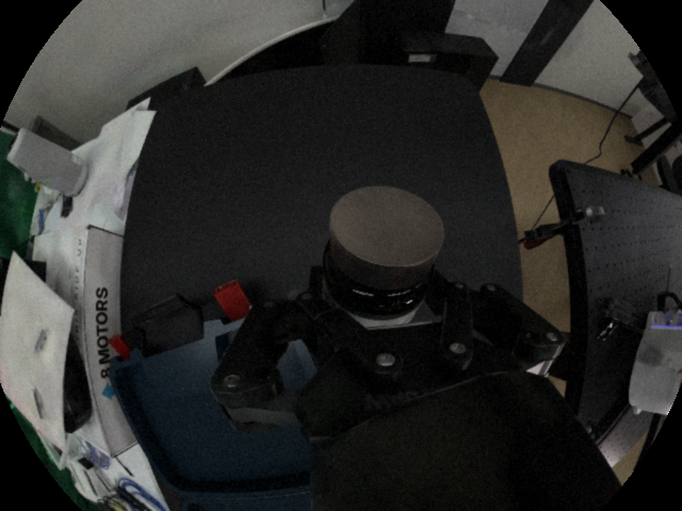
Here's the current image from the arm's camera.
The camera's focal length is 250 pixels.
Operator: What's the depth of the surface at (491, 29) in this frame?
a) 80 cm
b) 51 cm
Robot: a) 80 cm
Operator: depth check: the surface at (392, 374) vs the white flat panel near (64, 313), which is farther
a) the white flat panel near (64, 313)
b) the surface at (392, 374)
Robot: a) the white flat panel near (64, 313)
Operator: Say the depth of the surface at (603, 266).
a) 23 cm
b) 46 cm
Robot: a) 23 cm
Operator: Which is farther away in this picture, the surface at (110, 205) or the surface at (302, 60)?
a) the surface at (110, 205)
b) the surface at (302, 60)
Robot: b) the surface at (302, 60)
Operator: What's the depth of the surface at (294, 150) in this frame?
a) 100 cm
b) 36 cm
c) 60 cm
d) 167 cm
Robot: b) 36 cm
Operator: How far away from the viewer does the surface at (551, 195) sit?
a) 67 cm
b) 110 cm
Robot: b) 110 cm
